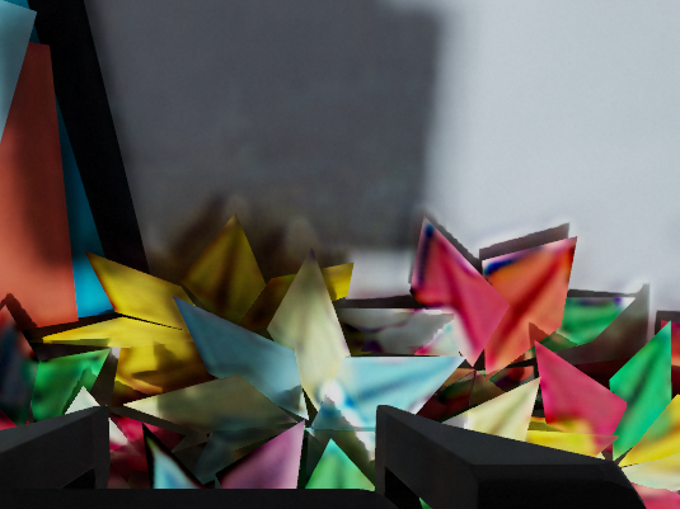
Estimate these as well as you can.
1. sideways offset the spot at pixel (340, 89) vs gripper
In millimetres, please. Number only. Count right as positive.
23
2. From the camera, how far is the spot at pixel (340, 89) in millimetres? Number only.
232
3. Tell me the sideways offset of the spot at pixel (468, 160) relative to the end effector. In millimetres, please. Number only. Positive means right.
58
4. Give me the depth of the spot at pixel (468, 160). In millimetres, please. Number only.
243
